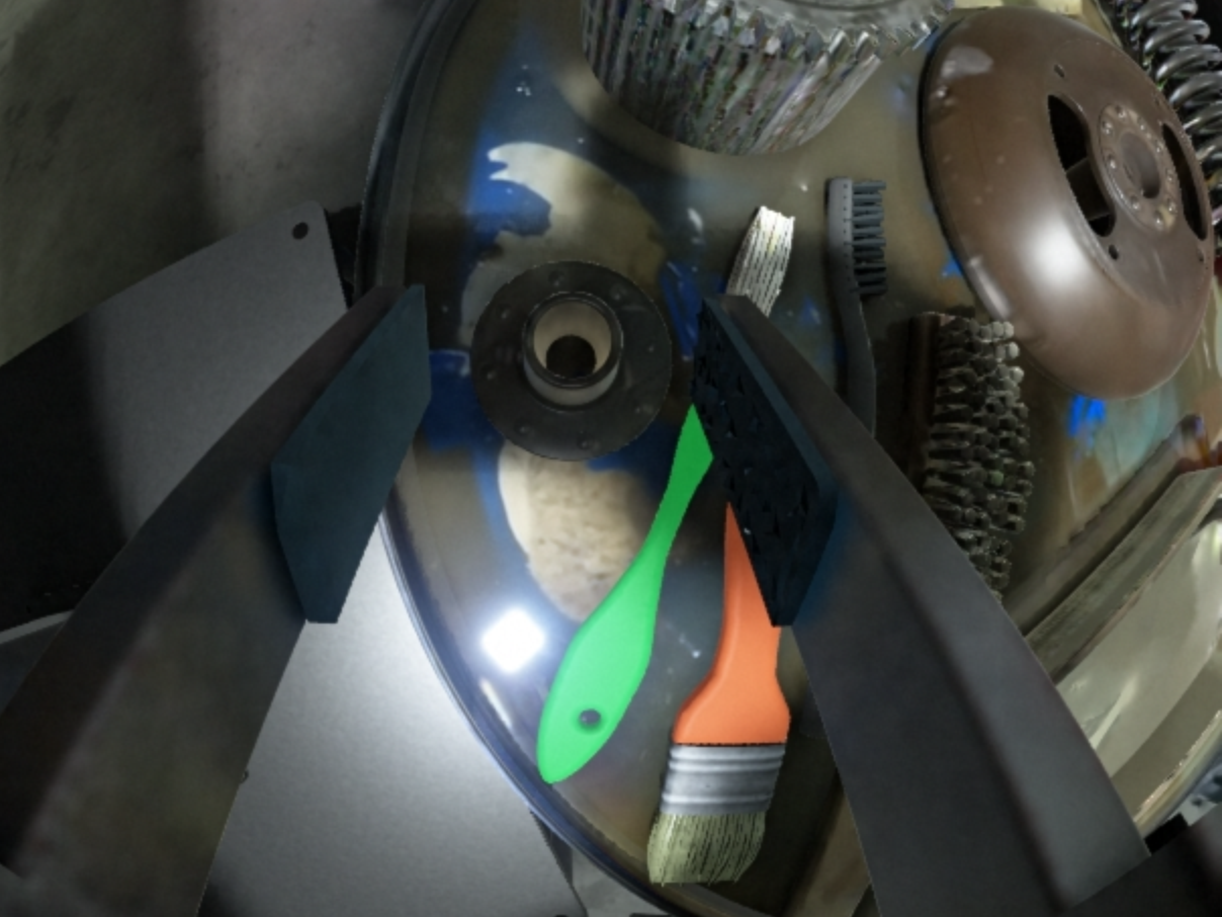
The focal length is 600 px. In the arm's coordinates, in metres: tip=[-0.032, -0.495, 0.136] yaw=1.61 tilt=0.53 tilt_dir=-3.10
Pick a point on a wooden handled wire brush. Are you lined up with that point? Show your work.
Wooden handled wire brush: pixel (935, 456)
Where the gripper would land: (561, 377)
Offset right in the picture: about 0.104 m
Offset up in the picture: about -0.021 m
Picture right, in the arm's axes = (cos(yaw), sin(yaw)) = (cos(1.61), sin(1.61)) = (-0.039, 0.999)
Picture up, in the arm's axes = (-sin(yaw), cos(yaw)) = (-0.999, -0.039)
Move = offset right * picture right + offset up * picture up = 0.104 * (-0.039, 0.999) + (-0.021) * (-0.999, -0.039) = (0.017, 0.105) m
Target = tip + move = (-0.032, -0.495) + (0.017, 0.105) = (-0.015, -0.390) m
Length of the move = sqrt(0.017^2 + 0.105^2) = 0.106 m
Lined up (within 0.02 m)? 0.106 >= 0.02, so no
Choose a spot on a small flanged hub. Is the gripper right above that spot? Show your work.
Small flanged hub: pixel (603, 306)
Where the gripper would land: (561, 377)
Offset right in the picture: about 0.009 m
Offset up in the picture: about 0.012 m
Picture right, in the arm's axes = (cos(yaw), sin(yaw)) = (cos(1.61), sin(1.61)) = (-0.039, 0.999)
Picture up, in the arm's axes = (-sin(yaw), cos(yaw)) = (-0.999, -0.039)
Move = offset right * picture right + offset up * picture up = 0.009 * (-0.039, 0.999) + 0.012 * (-0.999, -0.039) = (-0.012, 0.009) m
Target = tip + move = (-0.032, -0.495) + (-0.012, 0.009) = (-0.044, -0.486) m
Length of the move = sqrt((-0.012)^2 + 0.009^2) = 0.015 m
Lined up (within 0.02 m)? 0.015 < 0.02, so yes
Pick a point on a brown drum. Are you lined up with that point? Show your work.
Brown drum: pixel (1140, 310)
Where the gripper would land: (561, 377)
Offset right in the picture: about 0.185 m
Offset up in the picture: about 0.023 m
Picture right, in the arm's axes = (cos(yaw), sin(yaw)) = (cos(1.61), sin(1.61)) = (-0.039, 0.999)
Picture up, in the arm's axes = (-sin(yaw), cos(yaw)) = (-0.999, -0.039)
Move = offset right * picture right + offset up * picture up = 0.185 * (-0.039, 0.999) + 0.023 * (-0.999, -0.039) = (-0.030, 0.184) m
Target = tip + move = (-0.032, -0.495) + (-0.030, 0.184) = (-0.062, -0.311) m
Length of the move = sqrt((-0.030)^2 + 0.184^2) = 0.186 m
Lined up (within 0.02 m)? 0.186 >= 0.02, so no
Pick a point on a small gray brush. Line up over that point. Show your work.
Small gray brush: pixel (844, 249)
Where the gripper would land: (561, 377)
Offset right in the picture: about 0.083 m
Offset up in the picture: about 0.039 m
Picture right, in the arm's axes = (cos(yaw), sin(yaw)) = (cos(1.61), sin(1.61)) = (-0.039, 0.999)
Picture up, in the arm's axes = (-sin(yaw), cos(yaw)) = (-0.999, -0.039)
Move = offset right * picture right + offset up * picture up = 0.083 * (-0.039, 0.999) + 0.039 * (-0.999, -0.039) = (-0.042, 0.081) m
Target = tip + move = (-0.032, -0.495) + (-0.042, 0.081) = (-0.074, -0.414) m
Length of the move = sqrt((-0.042)^2 + 0.081^2) = 0.091 m
Lined up to begin with (within 0.02 m)? 0.091 >= 0.02, so no
